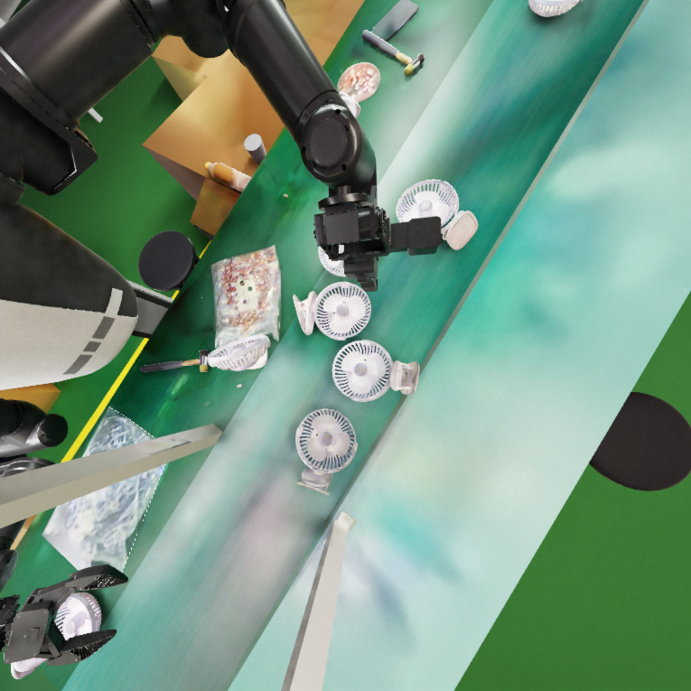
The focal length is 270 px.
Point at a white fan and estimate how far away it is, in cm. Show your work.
Pixel: (361, 370)
Edges: (375, 342), (375, 399)
Size in pixels = 399 - 342 = 57 px
Actual size: about 13.9 cm
Distance = focal length * actual size / size in pixels = 270 * 13.9 / 57 = 65.8 cm
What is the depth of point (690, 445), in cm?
80.2
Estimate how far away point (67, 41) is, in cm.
30.1
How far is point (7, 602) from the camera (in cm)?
49.1
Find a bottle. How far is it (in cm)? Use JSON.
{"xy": [232, 181], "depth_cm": 101.4}
